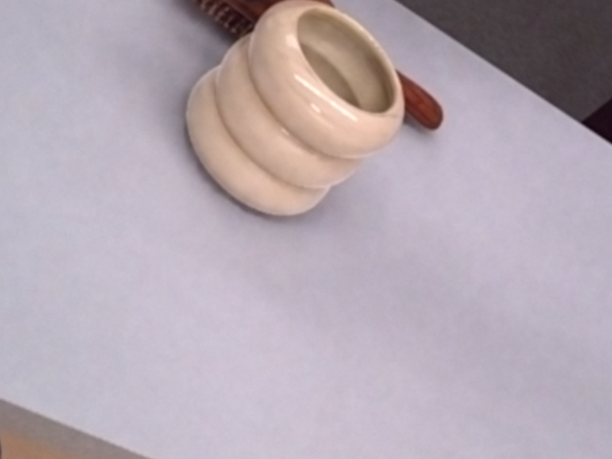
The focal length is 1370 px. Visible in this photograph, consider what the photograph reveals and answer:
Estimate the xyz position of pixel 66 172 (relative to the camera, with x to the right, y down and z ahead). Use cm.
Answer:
(-12.7, -3.1, 74.0)

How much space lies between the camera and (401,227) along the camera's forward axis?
91.6cm

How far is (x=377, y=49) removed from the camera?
823 mm

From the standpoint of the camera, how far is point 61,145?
0.75 metres

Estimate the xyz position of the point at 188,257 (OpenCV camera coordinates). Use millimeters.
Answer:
(-65, 15, 764)

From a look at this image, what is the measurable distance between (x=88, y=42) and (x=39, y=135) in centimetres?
9.3

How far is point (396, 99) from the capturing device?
80.4 cm

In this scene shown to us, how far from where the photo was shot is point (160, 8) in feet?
2.88

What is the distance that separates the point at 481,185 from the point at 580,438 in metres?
0.21

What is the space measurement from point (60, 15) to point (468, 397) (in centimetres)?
34.0

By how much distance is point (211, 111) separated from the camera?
31.54 inches

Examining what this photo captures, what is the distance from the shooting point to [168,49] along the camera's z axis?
0.86m

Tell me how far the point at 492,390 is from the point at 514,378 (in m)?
0.03

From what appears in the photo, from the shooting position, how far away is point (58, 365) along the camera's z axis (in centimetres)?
66.3
